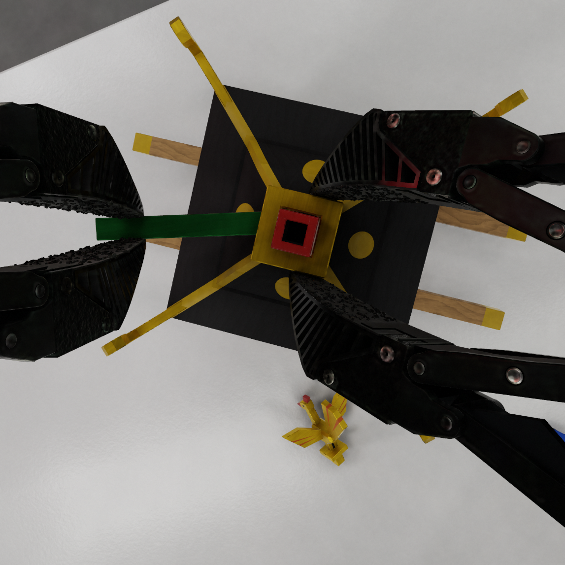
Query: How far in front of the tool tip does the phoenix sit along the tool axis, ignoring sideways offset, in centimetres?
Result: 15.8
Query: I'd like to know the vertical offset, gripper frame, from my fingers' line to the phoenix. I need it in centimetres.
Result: 17.4 down
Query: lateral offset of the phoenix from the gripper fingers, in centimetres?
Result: 8.9 to the right
